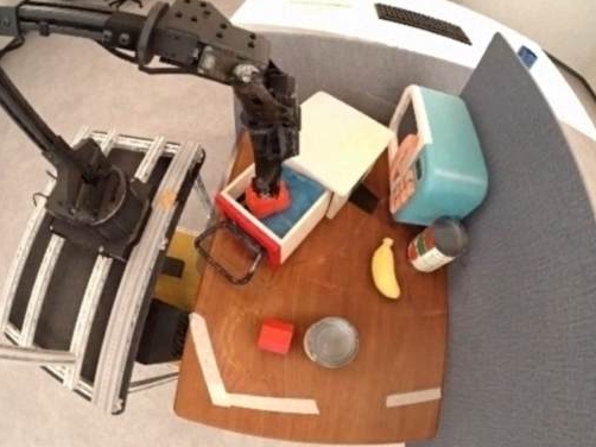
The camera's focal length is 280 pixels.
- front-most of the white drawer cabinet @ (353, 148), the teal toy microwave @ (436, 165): the teal toy microwave
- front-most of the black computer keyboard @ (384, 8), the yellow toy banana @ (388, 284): the yellow toy banana
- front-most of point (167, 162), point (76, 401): point (167, 162)
